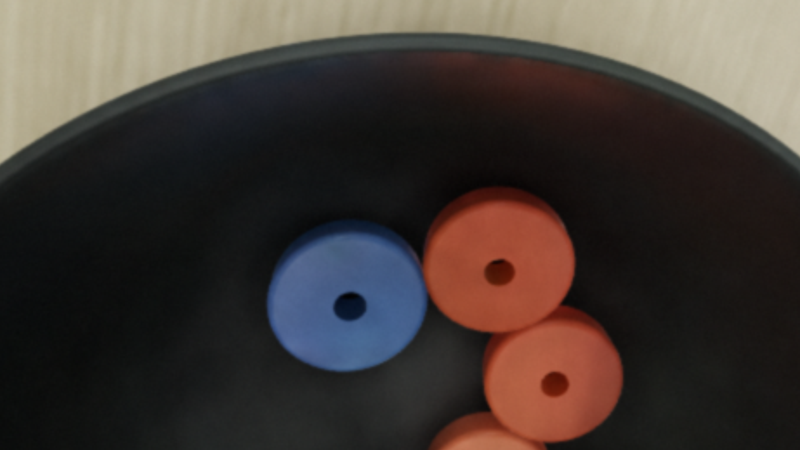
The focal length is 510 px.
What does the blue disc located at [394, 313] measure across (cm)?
3.6
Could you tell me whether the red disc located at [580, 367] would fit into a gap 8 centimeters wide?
Yes.
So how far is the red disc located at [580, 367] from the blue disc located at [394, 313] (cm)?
5.0
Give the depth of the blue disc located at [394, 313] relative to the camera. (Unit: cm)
12.3
